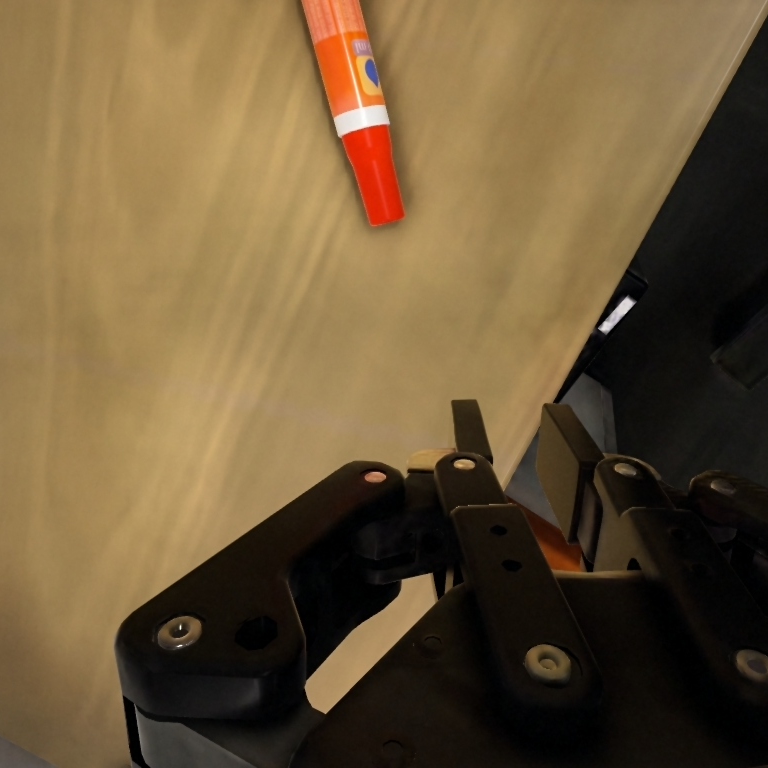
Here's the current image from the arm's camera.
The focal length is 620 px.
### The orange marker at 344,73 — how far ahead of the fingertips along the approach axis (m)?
0.038

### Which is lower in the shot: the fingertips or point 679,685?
point 679,685

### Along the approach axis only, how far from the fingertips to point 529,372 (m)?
0.038

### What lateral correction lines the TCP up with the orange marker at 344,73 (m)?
left 0.044

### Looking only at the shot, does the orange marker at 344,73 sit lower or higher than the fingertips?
higher

